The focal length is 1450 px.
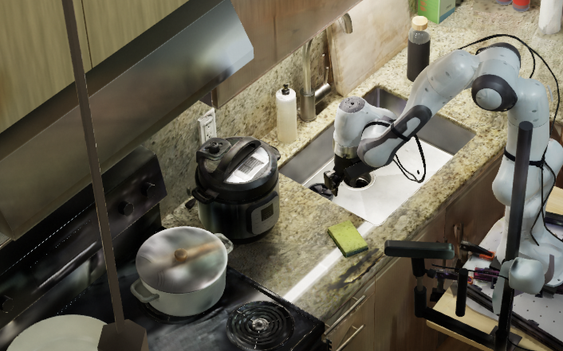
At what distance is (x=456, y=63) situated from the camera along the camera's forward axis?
3.79 metres

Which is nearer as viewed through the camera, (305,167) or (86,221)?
(86,221)

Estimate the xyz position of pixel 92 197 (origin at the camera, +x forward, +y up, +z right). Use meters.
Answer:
(3.847, -0.059, -0.501)

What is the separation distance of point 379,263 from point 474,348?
1.01m

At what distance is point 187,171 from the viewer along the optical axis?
426.2cm

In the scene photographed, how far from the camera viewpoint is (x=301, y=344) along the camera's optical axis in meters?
3.83

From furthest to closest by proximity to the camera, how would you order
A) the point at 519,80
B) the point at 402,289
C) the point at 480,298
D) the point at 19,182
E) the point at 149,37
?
1. the point at 402,289
2. the point at 480,298
3. the point at 519,80
4. the point at 149,37
5. the point at 19,182

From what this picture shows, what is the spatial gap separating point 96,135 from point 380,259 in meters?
1.21

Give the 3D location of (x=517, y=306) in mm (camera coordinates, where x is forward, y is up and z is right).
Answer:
(4124, -370, 668)

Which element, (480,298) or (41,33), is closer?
(41,33)

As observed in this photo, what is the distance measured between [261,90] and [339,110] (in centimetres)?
44.6

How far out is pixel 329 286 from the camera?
4.05m

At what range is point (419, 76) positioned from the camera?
12.758 feet

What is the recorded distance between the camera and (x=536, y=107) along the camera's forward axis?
12.457 feet

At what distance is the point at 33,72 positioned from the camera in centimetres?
308.3

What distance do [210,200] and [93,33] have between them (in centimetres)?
96.8

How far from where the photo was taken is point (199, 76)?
3.36 meters
